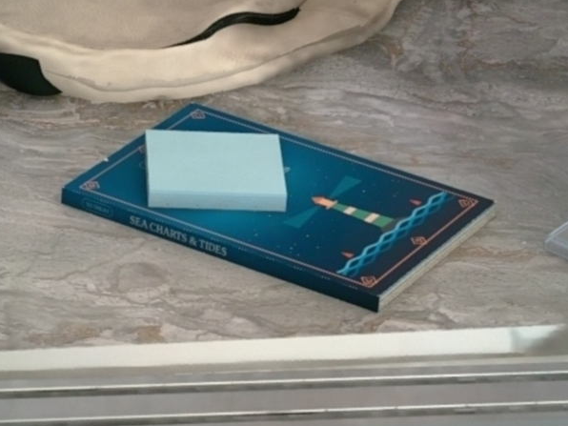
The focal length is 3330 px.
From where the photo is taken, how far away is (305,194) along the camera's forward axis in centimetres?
187.9

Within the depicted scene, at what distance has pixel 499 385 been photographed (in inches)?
68.10

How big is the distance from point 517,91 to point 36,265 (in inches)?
14.96

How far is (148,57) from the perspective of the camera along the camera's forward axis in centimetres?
199.1

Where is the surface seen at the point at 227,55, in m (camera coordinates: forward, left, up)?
(2.018, 0.034, 0.095)

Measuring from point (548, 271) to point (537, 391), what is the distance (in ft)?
0.43

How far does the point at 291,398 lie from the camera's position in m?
1.70

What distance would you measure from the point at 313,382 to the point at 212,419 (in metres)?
0.06

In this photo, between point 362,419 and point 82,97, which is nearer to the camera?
point 362,419

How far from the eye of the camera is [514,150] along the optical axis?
6.470ft

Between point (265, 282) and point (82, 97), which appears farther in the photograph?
point (82, 97)

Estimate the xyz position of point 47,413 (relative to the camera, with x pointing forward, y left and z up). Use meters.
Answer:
(1.673, 0.119, -0.101)

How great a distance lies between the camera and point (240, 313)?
1.78 m

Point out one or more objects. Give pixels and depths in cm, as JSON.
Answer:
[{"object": "blue book", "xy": [345, 227], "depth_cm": 184.8}, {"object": "light blue square block", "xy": [189, 177], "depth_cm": 186.4}]

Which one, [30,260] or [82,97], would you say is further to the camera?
[82,97]

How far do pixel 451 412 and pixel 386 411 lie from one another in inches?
1.40

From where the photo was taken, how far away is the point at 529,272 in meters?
1.84

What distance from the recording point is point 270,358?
1.76m
